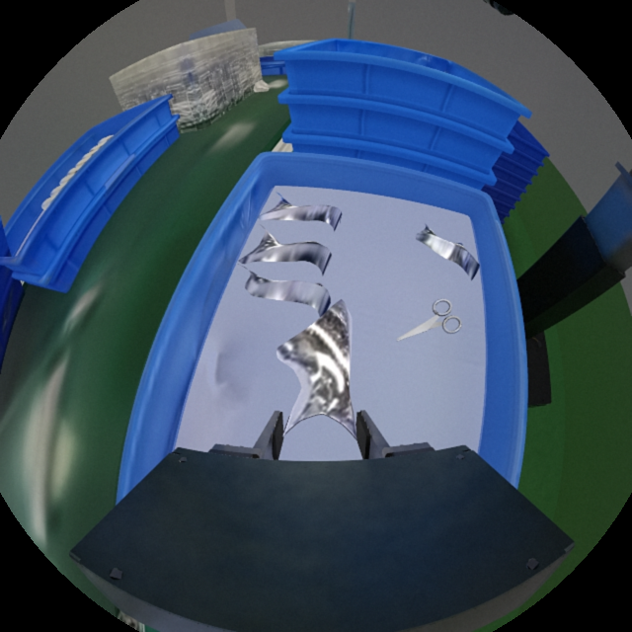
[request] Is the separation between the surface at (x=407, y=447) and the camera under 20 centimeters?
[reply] Yes
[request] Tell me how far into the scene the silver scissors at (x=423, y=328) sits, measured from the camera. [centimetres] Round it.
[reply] 26 centimeters
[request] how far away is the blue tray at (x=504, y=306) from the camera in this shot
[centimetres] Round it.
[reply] 24 centimeters
